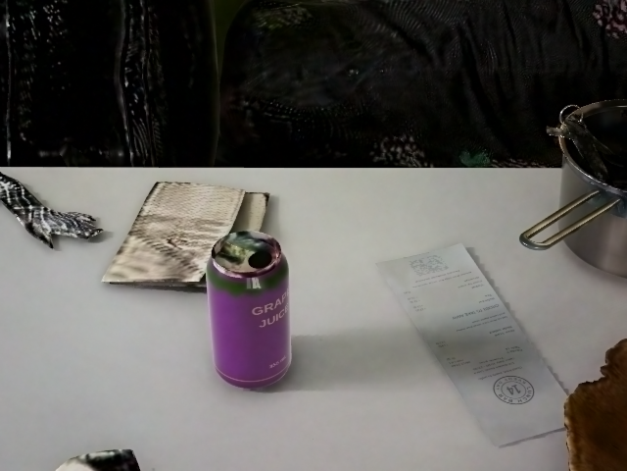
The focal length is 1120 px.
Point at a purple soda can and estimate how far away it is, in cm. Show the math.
Location: (249, 270)
Edges: (245, 230), (251, 388)
Span in the image = √((251 − 245)² + (388 − 230)²) = 158 px
Real span ≈ 13.0 cm
Distance = focal length × real span ÷ span in the image = 1120 × 13.0 ÷ 158 = 92.2 cm
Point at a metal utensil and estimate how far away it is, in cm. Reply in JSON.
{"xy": [578, 133], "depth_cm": 104.3}
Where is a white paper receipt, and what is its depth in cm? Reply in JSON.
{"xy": [533, 406], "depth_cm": 90.3}
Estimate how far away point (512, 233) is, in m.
1.097
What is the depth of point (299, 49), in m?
1.544
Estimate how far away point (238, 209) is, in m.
1.106
